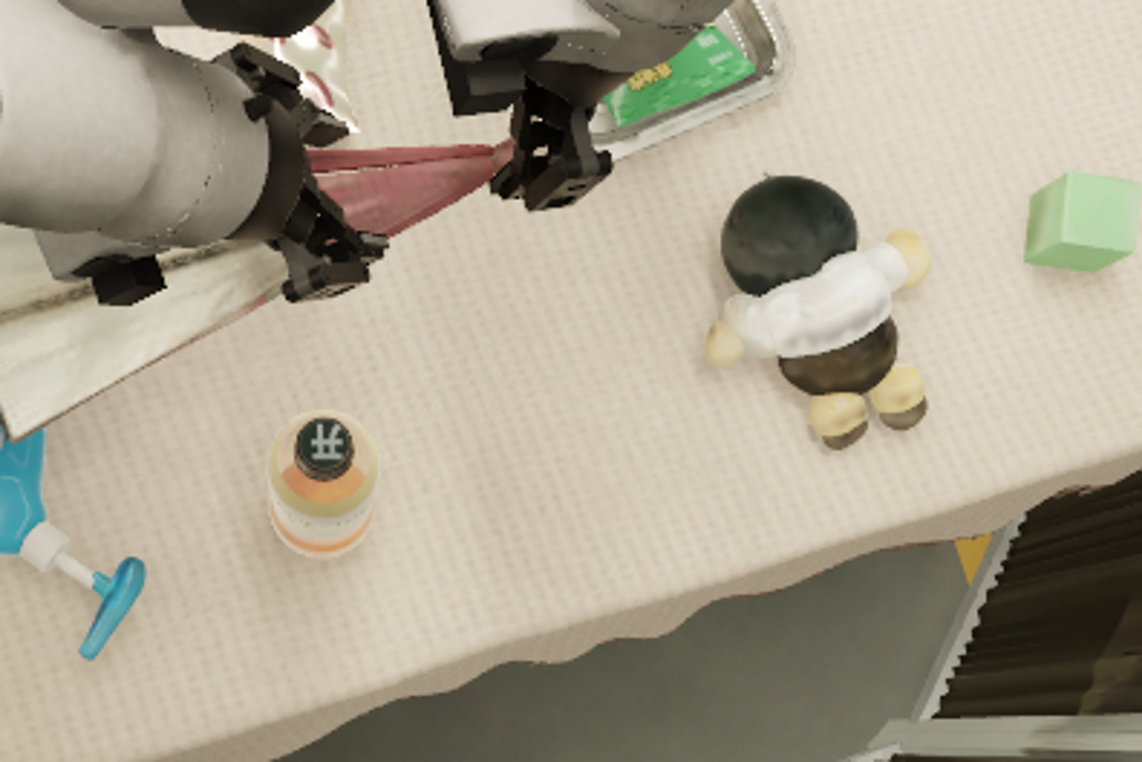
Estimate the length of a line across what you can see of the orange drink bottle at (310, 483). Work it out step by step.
Real span ≈ 5.9 cm
Edges: (268, 483), (377, 483)
Span in pixels = 377 − 268 = 109 px
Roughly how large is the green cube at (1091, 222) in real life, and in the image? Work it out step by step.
Real span ≈ 7.0 cm
Edges: (1030, 214), (1135, 229)
Span in pixels = √((1135 − 1030)² + (229 − 214)²) = 106 px
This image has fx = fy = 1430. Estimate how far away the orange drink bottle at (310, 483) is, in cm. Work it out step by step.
Depth = focal length × real span ÷ span in pixels = 1430 × 5.9 ÷ 109 = 77.4 cm
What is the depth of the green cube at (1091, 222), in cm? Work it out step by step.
Depth = focal length × real span ÷ span in pixels = 1430 × 7.0 ÷ 106 = 94.4 cm
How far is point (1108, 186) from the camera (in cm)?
97.7
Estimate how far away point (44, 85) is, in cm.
52.7
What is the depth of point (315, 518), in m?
0.788
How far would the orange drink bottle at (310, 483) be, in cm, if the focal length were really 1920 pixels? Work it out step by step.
Depth = focal length × real span ÷ span in pixels = 1920 × 5.9 ÷ 109 = 103.9 cm
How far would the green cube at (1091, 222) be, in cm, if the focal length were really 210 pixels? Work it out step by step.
Depth = focal length × real span ÷ span in pixels = 210 × 7.0 ÷ 106 = 13.9 cm
